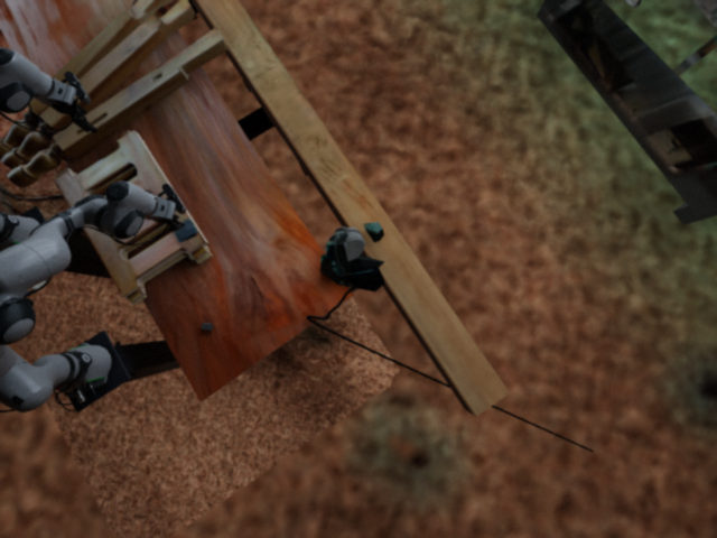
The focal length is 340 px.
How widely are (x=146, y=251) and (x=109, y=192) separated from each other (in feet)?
1.388

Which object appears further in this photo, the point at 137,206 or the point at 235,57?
the point at 235,57

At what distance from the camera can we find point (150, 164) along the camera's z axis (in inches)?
58.01

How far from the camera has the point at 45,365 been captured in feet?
3.665

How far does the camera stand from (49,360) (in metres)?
1.155

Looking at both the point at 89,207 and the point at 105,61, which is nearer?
the point at 89,207

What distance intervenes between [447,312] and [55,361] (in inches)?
56.20

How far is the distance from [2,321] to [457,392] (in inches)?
57.34

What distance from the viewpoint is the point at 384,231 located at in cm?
147.7

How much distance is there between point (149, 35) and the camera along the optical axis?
5.131 ft

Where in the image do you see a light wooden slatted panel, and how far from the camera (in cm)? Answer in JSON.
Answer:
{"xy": [170, 262], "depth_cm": 145.1}

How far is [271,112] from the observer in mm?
1559

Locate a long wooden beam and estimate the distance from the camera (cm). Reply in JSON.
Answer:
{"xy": [440, 339], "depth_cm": 141.5}

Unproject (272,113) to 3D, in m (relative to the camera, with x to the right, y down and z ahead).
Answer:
(-0.388, -0.703, 1.555)

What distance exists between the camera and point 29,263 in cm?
86.3

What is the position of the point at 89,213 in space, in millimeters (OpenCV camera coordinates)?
(-845, -174, 1077)

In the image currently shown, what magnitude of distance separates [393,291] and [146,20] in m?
1.668

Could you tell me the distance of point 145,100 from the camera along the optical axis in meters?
1.534

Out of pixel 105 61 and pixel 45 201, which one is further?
pixel 45 201
